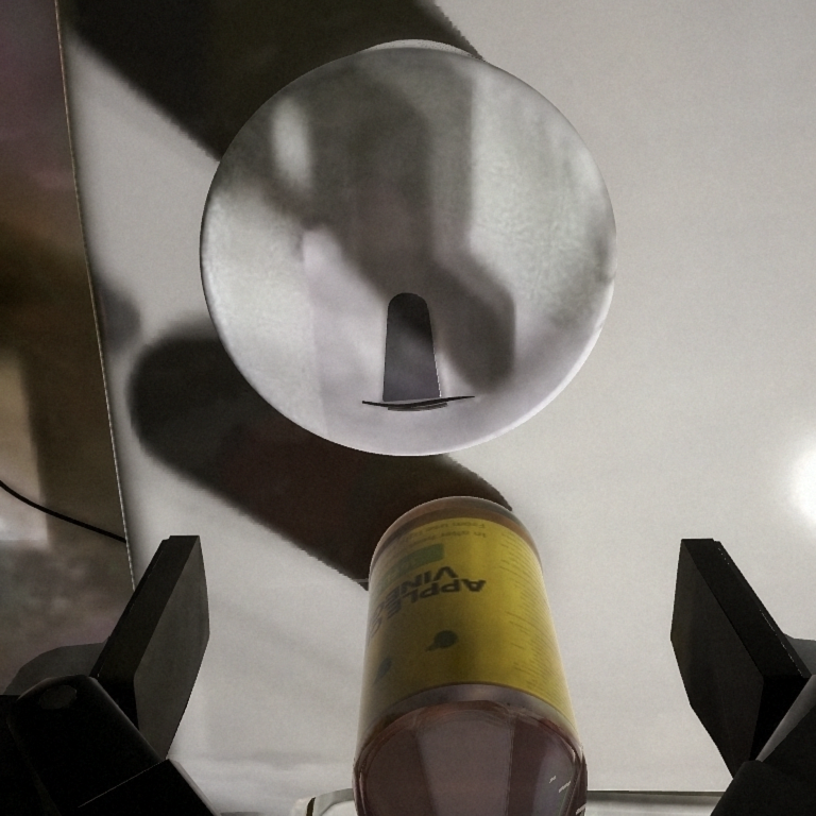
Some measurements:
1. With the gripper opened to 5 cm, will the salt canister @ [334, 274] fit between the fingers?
no
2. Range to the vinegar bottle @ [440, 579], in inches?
11.5 in
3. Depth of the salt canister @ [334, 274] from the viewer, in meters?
0.173 m
